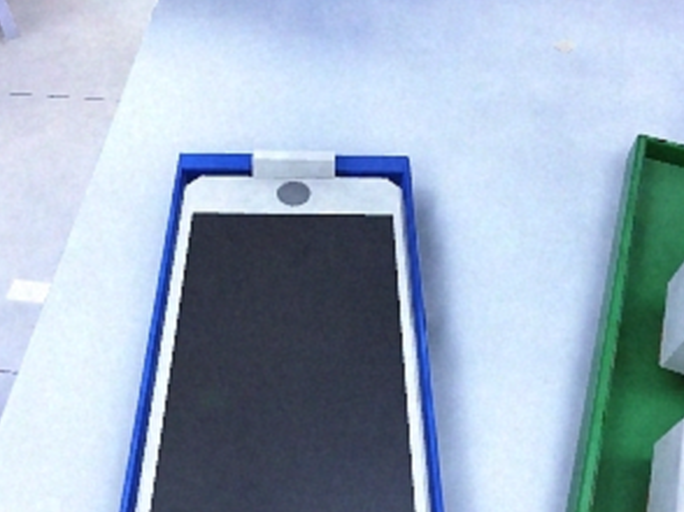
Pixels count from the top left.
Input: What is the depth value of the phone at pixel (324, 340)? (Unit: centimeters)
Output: 15.0
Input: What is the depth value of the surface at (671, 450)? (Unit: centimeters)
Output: 12.9
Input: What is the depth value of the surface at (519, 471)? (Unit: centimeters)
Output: 14.5
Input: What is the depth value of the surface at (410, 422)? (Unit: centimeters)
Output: 13.9
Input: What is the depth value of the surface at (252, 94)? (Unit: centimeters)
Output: 22.0
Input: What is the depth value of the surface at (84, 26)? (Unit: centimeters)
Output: 147.4
